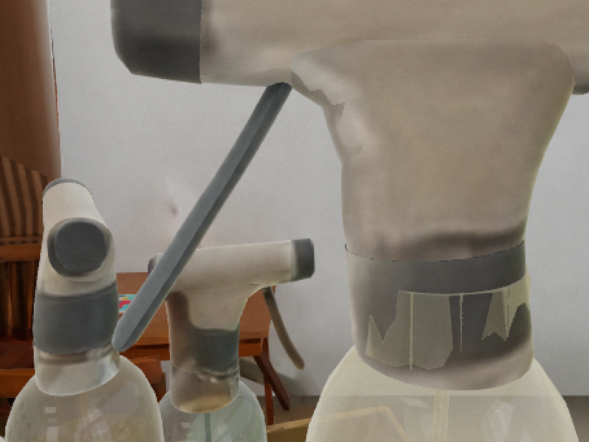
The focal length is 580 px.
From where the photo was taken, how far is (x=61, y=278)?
240 mm

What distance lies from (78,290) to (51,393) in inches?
1.84

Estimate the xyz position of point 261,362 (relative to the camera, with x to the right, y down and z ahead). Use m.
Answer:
(-0.083, 0.390, 1.708)

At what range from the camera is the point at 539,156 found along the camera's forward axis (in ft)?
0.303

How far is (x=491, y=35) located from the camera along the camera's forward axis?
0.082 metres

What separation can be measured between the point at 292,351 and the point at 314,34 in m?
0.247

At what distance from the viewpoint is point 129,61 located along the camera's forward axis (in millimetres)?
82

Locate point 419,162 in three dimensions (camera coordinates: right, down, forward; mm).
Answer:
(19, -9, 86)

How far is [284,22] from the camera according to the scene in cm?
7.9

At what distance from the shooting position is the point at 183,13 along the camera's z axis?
78 millimetres

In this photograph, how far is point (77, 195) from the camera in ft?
0.885

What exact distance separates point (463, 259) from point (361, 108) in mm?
30

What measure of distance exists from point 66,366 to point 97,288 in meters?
0.034

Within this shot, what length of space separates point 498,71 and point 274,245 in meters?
0.219

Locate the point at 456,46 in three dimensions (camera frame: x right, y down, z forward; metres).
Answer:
(0.024, -0.026, 0.082)

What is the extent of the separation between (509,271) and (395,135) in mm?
31

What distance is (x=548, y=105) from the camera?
0.087 meters

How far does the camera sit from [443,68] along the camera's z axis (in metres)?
0.082
